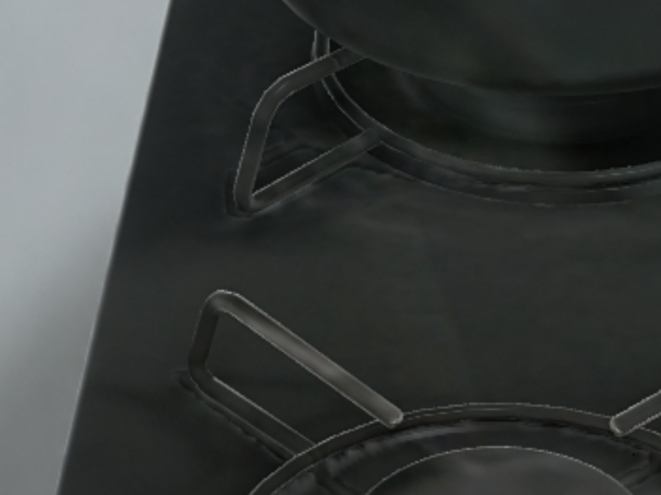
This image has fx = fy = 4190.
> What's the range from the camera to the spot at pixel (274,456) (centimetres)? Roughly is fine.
102 cm.
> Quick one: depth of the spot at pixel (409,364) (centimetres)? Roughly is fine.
Around 105 cm.
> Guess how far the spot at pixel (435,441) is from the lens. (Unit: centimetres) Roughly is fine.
About 102 cm from the camera.
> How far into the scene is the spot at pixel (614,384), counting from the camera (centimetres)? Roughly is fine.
It's about 104 cm away.
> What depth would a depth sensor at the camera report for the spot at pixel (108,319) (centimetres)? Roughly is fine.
I'd estimate 107 cm.
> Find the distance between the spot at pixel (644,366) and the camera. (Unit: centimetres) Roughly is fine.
The spot at pixel (644,366) sits about 105 cm away.
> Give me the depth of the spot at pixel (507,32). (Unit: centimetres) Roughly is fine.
Roughly 106 cm.
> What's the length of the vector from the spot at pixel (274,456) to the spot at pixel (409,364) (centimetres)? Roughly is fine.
Close to 5 cm.
